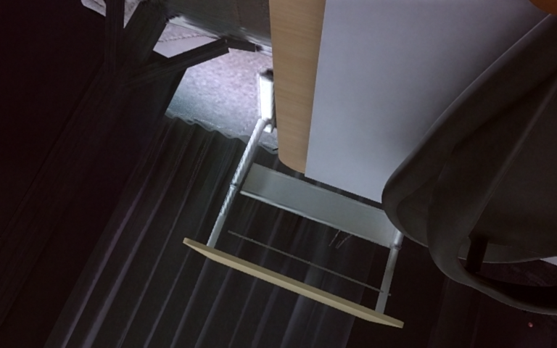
1. Give the depth of the point at (452, 146) relative to the camera. (in cm)
16.0
2. does the point at (437, 204) exceed 8 cm in distance from the camera
Reply YES or NO.
YES
3. From where this photo was taken, how far away is the point at (376, 197)? (in cm)
42.9
